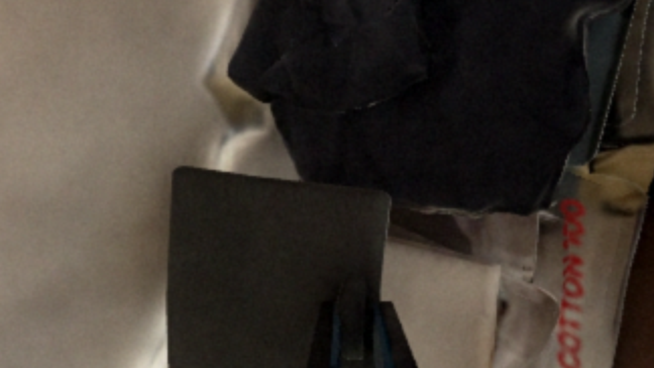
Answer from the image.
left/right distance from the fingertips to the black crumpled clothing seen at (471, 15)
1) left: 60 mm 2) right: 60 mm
2) right: 60 mm
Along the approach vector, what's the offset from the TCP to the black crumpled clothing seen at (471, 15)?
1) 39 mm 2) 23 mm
2) 23 mm
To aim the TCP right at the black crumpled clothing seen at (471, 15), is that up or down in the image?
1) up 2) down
1) up
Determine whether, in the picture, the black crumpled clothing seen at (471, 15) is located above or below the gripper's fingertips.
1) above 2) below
1) above
